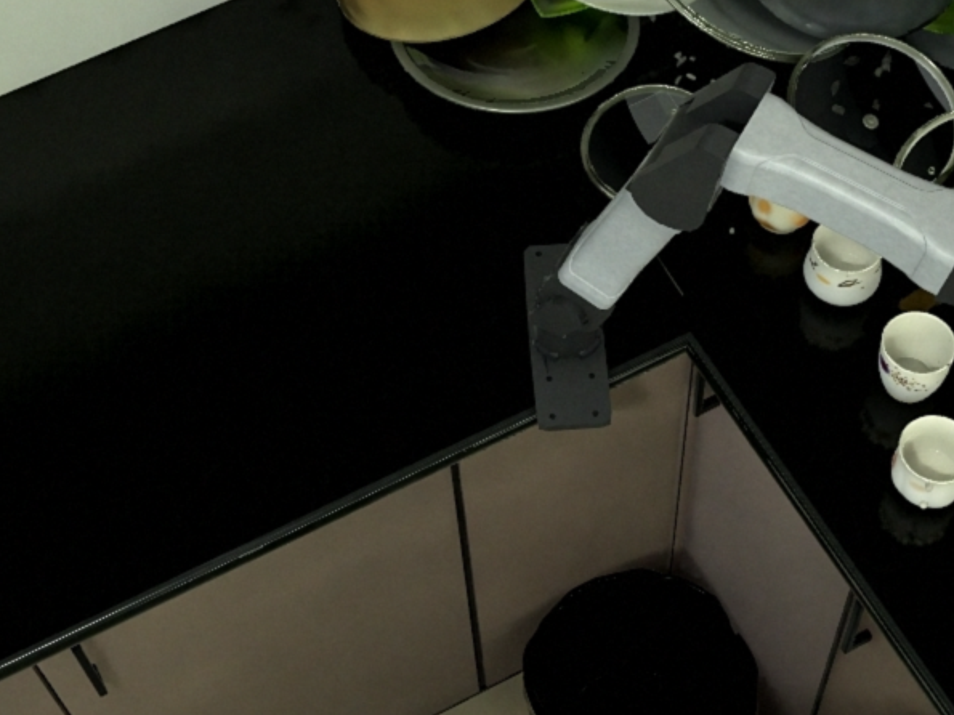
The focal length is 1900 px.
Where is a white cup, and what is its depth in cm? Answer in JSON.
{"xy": [924, 448], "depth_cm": 172.1}
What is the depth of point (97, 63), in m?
2.026
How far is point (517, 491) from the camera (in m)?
2.028
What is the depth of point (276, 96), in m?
1.988
